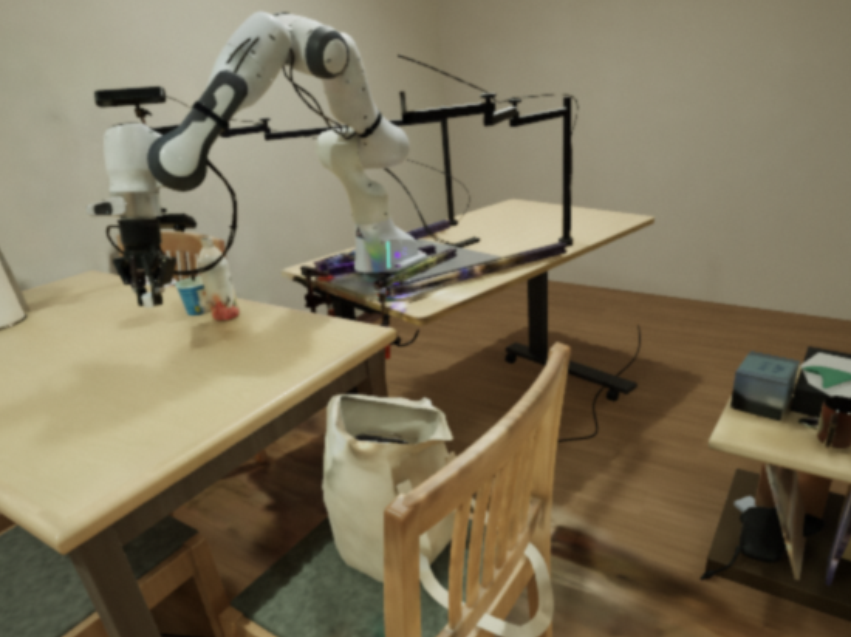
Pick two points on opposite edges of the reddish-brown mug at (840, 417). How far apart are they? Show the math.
Actual size ≈ 12.2 cm
Edges: (834, 448), (845, 397)
Size in pixels = √((845 − 834)² + (448 − 397)²) = 52 px
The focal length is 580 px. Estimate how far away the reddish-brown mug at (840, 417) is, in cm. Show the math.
Distance from the camera = focal length × actual size ÷ size in pixels = 580 × 12.2 ÷ 52 = 136.1 cm
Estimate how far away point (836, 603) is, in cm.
142.1
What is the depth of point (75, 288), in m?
1.803
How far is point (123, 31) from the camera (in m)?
1.970
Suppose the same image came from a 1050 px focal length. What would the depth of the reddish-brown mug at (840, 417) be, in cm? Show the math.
Distance from the camera = focal length × actual size ÷ size in pixels = 1050 × 12.2 ÷ 52 = 246.3 cm
